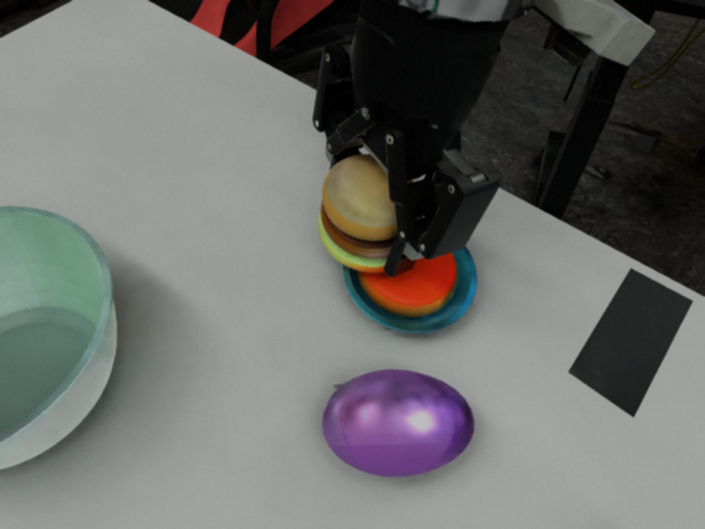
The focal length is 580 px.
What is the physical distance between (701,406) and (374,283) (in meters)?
0.224

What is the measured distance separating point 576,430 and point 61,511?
0.310m

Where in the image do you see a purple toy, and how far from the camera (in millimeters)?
(355, 421), 306 millimeters

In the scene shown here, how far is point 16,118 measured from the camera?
0.516 meters

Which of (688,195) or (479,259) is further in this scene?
(688,195)

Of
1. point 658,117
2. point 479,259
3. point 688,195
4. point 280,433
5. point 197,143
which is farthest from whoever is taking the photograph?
point 658,117

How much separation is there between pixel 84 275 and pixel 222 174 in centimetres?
14.9

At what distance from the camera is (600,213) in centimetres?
148.8

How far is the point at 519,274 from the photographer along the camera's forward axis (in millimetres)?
428

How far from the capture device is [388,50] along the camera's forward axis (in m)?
0.269

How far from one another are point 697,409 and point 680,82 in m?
1.760

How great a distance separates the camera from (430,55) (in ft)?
0.871

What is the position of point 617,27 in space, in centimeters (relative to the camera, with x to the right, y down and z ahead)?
(12.7, -11.4, 27.7)

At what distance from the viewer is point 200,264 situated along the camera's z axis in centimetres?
42.9

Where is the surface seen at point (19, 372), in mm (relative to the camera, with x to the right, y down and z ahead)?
(-217, 70, 376)

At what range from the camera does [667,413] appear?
14.49 inches

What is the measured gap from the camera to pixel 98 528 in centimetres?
32.6
